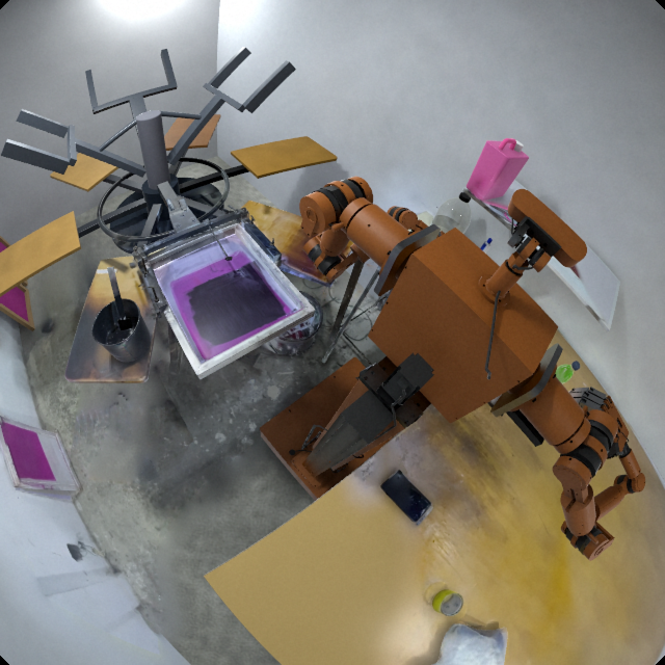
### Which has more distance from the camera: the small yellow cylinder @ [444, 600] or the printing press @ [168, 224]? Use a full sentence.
When the printing press @ [168, 224] and the small yellow cylinder @ [444, 600] are compared by camera distance, the farther is the printing press.

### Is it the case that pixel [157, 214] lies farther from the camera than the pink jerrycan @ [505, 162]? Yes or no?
yes

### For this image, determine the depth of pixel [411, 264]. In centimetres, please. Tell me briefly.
Along the camera's viewing axis, pixel [411, 264] is 55 cm out.

